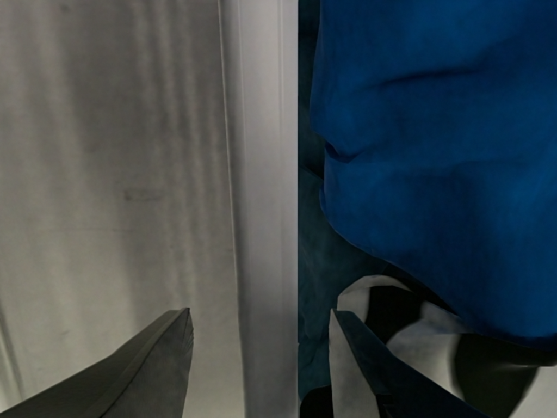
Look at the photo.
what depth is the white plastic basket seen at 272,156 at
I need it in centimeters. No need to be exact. 10 centimeters
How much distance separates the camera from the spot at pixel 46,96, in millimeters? 188 millimeters
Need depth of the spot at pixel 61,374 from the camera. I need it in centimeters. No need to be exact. 24 centimeters
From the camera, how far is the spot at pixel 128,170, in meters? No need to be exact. 0.21 meters
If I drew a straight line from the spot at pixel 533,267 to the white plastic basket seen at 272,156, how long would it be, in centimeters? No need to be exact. 6 centimeters
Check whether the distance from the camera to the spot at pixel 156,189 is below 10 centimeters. no
